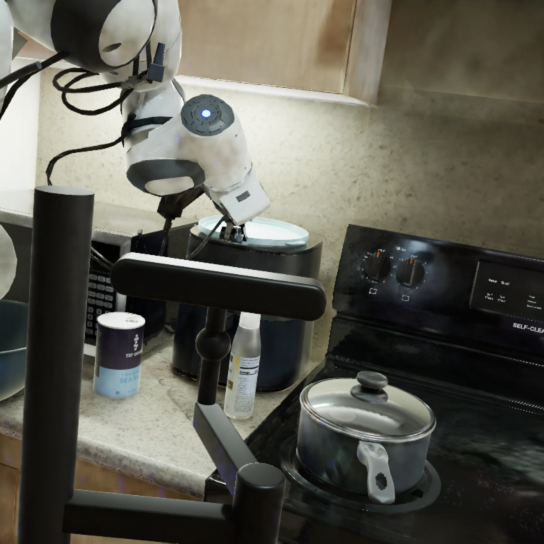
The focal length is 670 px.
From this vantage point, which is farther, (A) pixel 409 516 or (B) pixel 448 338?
(B) pixel 448 338

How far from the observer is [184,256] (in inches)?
58.71

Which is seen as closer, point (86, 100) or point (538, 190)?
point (538, 190)

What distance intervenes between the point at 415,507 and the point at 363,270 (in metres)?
0.55

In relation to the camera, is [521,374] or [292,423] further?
[521,374]

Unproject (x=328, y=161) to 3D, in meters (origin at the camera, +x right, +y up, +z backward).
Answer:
(0.123, 0.243, -1.459)

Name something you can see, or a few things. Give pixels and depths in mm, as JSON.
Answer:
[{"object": "cooking pot", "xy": [345, 461], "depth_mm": 870}, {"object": "salt canister", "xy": [117, 335], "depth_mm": 1186}, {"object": "spray bottle", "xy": [236, 397], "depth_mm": 1180}, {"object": "glass pot lid", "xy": [374, 416], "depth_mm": 890}]

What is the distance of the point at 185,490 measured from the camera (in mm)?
995

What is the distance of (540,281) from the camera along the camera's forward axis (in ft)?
4.06

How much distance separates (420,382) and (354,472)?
1.600 ft

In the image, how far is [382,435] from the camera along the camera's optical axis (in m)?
0.86

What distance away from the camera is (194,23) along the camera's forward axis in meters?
1.20

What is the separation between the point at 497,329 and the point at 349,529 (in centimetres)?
59.1

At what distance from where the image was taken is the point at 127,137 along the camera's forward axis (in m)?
0.96

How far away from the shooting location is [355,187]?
1.45 m

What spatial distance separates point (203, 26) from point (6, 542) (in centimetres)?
98.6

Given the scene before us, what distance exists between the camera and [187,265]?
0.53 meters

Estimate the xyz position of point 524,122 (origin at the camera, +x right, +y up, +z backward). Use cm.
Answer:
(49.6, 29.4, -130.7)
